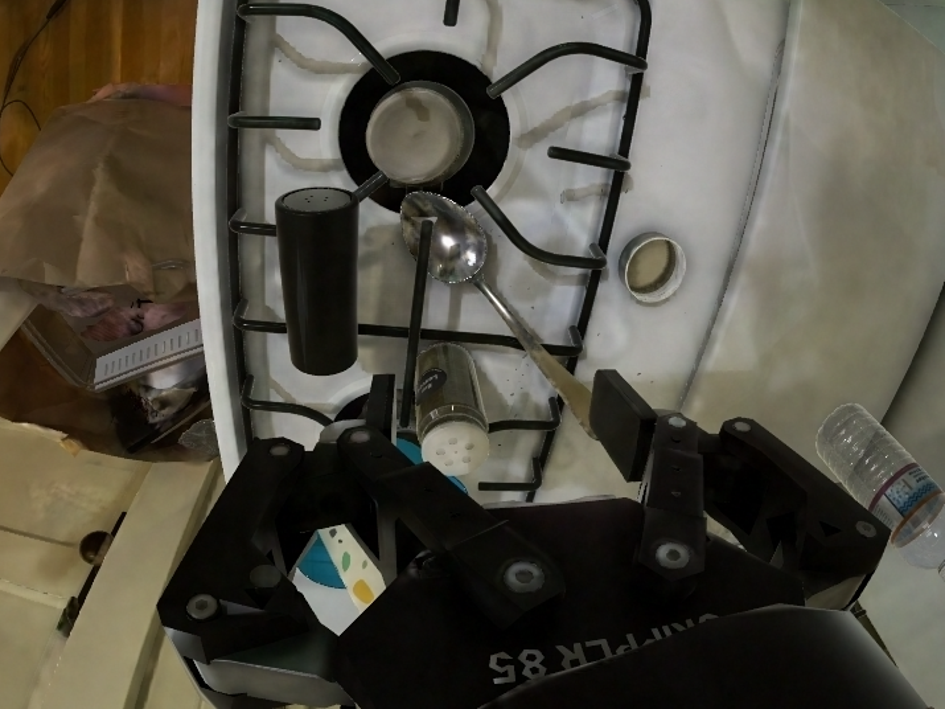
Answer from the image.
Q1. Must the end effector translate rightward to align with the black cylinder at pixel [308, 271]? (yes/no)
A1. no

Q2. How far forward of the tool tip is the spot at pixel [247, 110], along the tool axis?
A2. around 13.8 cm

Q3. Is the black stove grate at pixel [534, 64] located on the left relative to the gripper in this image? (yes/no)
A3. no

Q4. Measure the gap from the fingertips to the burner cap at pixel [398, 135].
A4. around 17.0 cm

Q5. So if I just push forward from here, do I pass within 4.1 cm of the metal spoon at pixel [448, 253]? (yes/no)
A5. yes

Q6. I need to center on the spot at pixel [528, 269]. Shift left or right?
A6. right

